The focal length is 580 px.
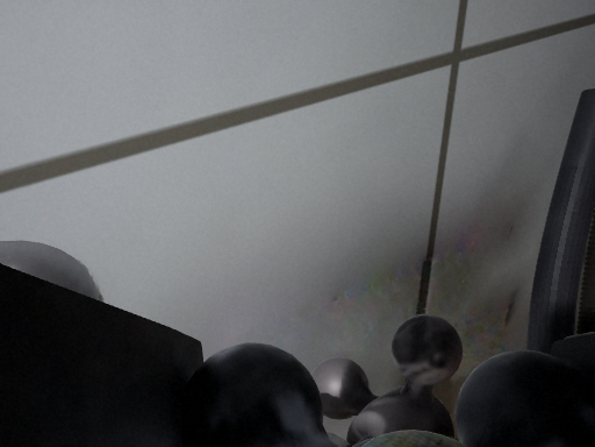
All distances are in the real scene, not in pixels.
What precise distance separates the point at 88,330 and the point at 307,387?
1.22 inches

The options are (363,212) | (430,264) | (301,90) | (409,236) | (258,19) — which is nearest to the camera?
(258,19)

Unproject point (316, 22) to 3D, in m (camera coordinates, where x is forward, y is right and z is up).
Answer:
(0.173, 0.006, 0.059)

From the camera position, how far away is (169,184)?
0.530ft

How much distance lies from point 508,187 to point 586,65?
74 millimetres

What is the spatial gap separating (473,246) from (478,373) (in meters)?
0.239

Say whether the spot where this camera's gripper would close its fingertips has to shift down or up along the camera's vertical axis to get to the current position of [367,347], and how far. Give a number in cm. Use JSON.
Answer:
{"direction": "down", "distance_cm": 3.7}

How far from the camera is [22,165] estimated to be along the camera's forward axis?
0.134m

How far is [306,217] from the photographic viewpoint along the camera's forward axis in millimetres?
204

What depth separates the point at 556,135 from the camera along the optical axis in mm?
306

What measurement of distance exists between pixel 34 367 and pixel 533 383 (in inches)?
1.95

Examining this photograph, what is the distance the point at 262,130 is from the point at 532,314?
0.475 ft

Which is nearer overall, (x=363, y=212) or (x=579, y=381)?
(x=579, y=381)

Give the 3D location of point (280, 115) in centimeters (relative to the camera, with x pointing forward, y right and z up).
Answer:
(17.8, -0.5, 3.3)

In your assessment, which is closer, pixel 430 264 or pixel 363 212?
pixel 363 212

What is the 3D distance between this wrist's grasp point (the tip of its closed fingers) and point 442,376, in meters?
0.056

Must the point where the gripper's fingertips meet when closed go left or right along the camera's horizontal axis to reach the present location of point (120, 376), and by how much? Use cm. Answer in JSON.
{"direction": "left", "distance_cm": 2.2}

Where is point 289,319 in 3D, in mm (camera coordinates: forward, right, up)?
(220, -3, -36)

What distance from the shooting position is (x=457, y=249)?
0.934ft

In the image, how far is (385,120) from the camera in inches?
8.30

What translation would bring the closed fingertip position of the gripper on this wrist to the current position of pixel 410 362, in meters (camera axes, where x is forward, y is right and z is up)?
(0.050, 0.016, -0.011)

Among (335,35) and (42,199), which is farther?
(335,35)

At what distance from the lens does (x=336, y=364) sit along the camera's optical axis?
149 mm

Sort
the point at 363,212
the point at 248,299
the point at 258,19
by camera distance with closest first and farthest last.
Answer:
the point at 258,19 < the point at 248,299 < the point at 363,212

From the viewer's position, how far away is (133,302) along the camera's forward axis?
16.9cm

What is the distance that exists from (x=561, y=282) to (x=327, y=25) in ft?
0.481

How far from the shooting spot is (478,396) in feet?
0.207
